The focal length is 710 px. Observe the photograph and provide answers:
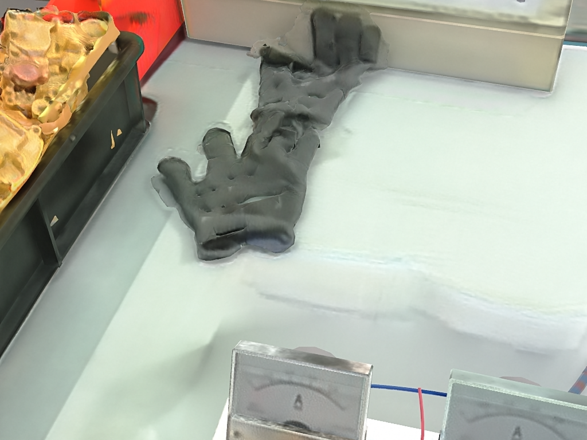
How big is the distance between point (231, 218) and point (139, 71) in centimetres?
25.4

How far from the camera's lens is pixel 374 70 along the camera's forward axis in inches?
28.39

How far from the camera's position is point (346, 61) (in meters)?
0.712

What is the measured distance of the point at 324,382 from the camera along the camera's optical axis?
0.318 metres

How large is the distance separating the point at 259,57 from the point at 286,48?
2.9cm

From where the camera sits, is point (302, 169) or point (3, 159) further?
point (302, 169)

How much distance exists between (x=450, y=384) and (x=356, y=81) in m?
0.455

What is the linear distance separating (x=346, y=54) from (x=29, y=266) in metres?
0.368

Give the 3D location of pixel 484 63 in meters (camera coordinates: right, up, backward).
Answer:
(0.186, 0.153, -0.690)

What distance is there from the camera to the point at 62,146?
1.714 ft

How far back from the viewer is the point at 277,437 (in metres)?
0.325

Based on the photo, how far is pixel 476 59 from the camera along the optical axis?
690 millimetres

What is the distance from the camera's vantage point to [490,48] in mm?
676

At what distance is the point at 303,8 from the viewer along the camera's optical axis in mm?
715

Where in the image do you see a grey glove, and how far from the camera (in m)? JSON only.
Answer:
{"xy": [328, 71], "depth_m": 0.725}

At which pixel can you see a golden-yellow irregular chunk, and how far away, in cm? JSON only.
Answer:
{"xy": [85, 31], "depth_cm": 59.9}

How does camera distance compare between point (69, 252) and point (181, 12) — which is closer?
point (69, 252)

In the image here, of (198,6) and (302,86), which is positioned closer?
(302,86)

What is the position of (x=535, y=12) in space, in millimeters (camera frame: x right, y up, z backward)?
(226, 193, -660)
